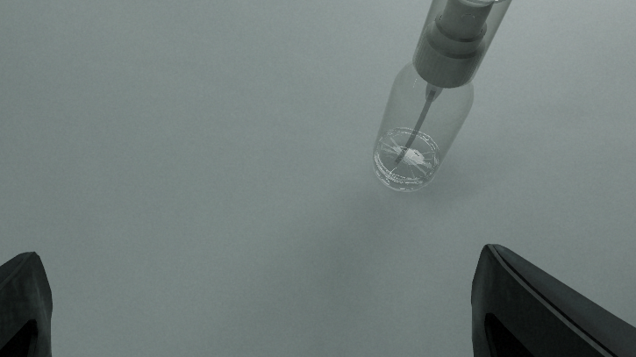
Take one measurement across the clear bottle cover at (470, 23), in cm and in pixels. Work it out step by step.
Physical size ≈ 2.3 cm
Endpoints: (430, 4), (495, 35)
Apparent size = √((495 − 430)² + (35 − 4)²) = 72 px
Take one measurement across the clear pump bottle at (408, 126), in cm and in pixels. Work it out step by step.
Physical size ≈ 3.1 cm
Endpoints: (382, 118), (454, 142)
Apparent size = √((454 − 382)² + (142 − 118)²) = 76 px
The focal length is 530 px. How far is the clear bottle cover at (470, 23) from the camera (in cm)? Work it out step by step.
Depth = focal length × physical size / apparent size = 530 × 2.3 / 72 = 16.9 cm
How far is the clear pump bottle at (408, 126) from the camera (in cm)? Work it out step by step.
Depth = focal length × physical size / apparent size = 530 × 3.1 / 76 = 21.6 cm
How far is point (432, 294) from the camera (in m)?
0.23
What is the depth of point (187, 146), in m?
0.27
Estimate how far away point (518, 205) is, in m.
0.25
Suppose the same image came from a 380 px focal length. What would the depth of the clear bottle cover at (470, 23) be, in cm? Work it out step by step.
Depth = focal length × physical size / apparent size = 380 × 2.3 / 72 = 12.1 cm
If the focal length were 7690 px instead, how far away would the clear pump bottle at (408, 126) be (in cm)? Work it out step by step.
Depth = focal length × physical size / apparent size = 7690 × 3.1 / 76 = 313.7 cm
